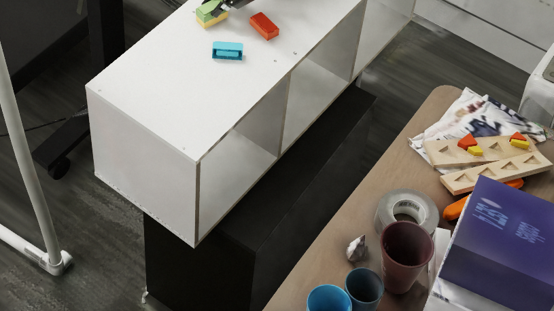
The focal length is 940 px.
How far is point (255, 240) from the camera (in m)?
2.028
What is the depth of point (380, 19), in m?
2.492
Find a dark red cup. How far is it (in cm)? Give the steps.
Pixel: (405, 252)
Endpoints: (405, 220), (409, 289)
Size in the image = √((409 − 405)² + (289 − 220)²) = 69 px
True size ≈ 12.9 cm
Distance = focal length × true size / size in the image = 940 × 12.9 / 69 = 175.7 cm
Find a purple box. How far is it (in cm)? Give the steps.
Pixel: (489, 265)
Endpoints: (491, 300), (533, 195)
Size in the image = √((533 − 491)² + (300 − 195)²) = 113 px
True size ≈ 18.4 cm
Distance = focal length × true size / size in the image = 940 × 18.4 / 113 = 153.1 cm
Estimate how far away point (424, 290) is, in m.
1.691
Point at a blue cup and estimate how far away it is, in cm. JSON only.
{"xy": [321, 309], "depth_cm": 164.6}
